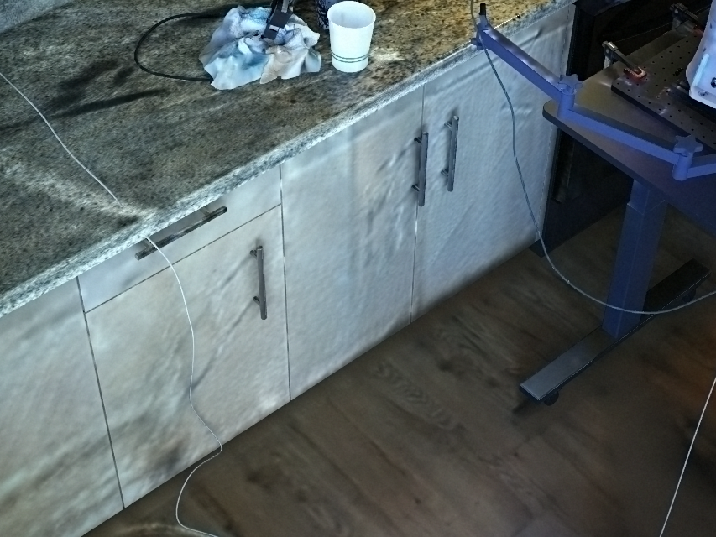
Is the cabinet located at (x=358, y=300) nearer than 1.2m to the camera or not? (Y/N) N
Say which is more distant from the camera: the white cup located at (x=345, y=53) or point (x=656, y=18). point (x=656, y=18)
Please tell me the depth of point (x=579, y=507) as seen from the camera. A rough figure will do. 2.9m
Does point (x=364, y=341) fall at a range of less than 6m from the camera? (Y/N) Y
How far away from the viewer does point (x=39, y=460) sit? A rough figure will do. 2.5m
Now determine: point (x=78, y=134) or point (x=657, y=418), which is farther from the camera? point (x=657, y=418)
